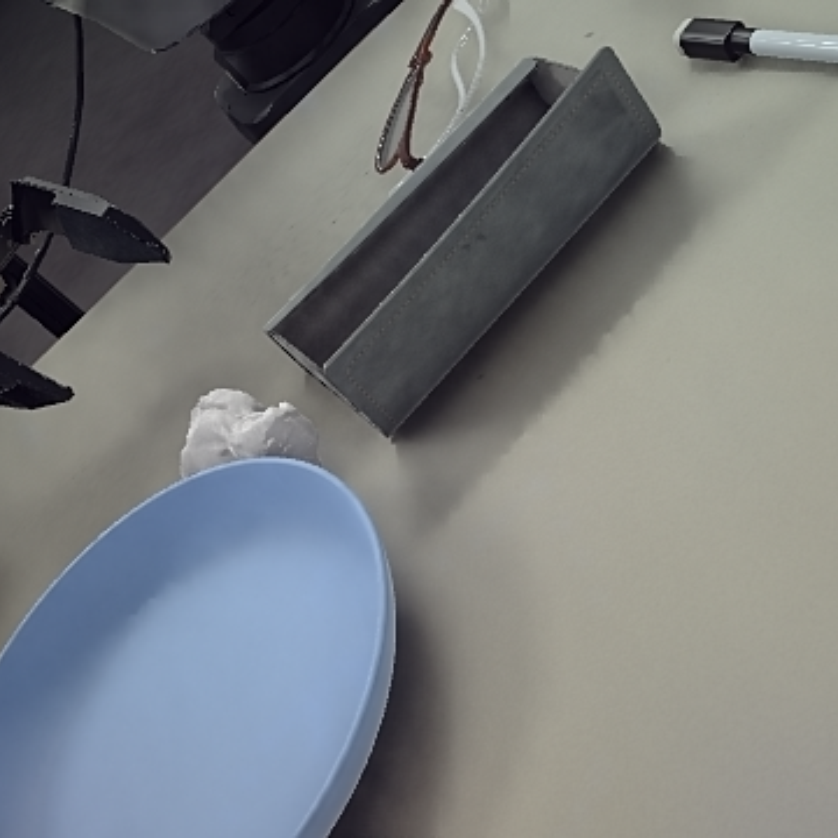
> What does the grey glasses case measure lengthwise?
approximately 16 centimeters
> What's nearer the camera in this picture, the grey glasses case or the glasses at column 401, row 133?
the grey glasses case
